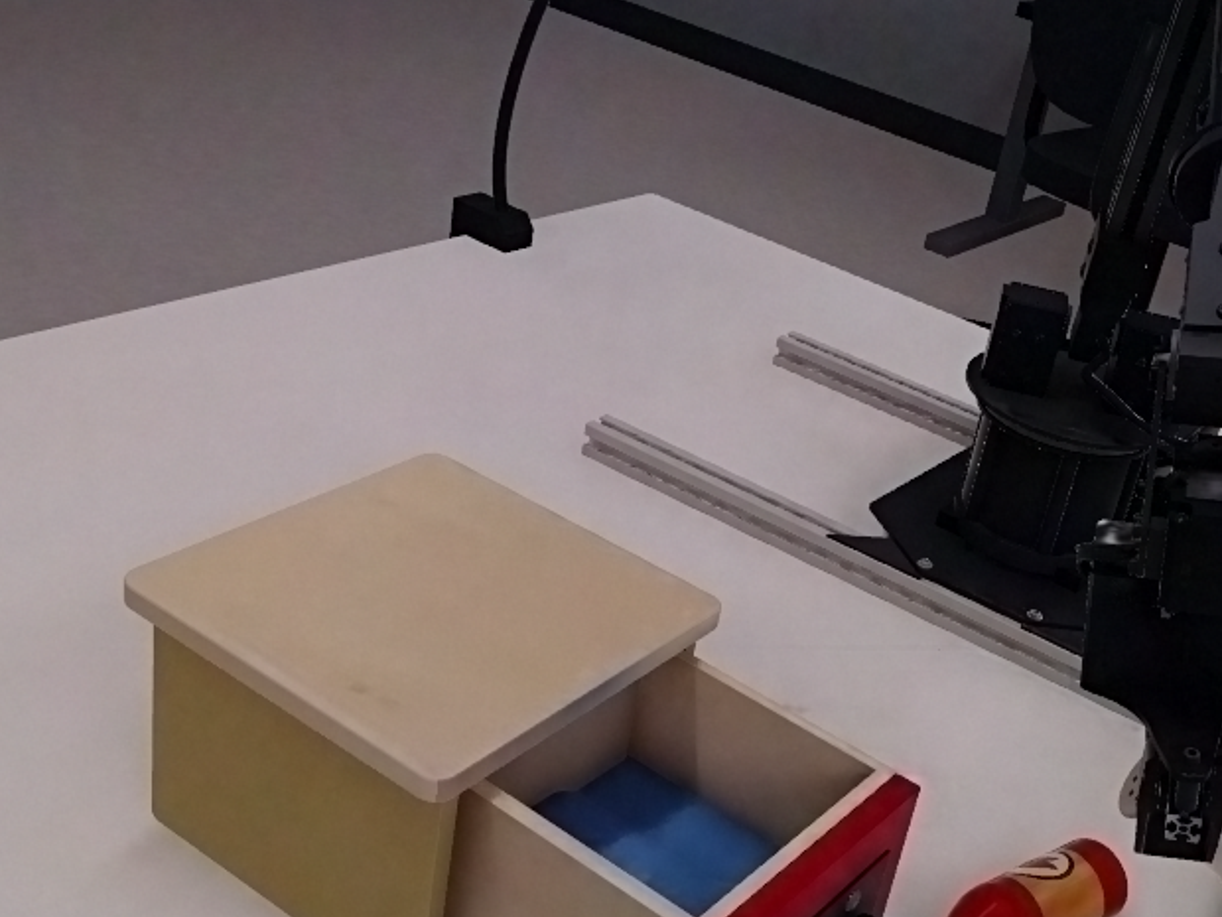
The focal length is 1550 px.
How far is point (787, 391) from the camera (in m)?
1.01
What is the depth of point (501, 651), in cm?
52.3
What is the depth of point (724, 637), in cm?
74.7
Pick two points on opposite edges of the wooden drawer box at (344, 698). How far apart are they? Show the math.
Physical size ~ 17.2 cm
Edge pixels: (217, 862), (508, 489)
Apparent size = sqrt((508 - 217)**2 + (862 - 489)**2) = 473 px
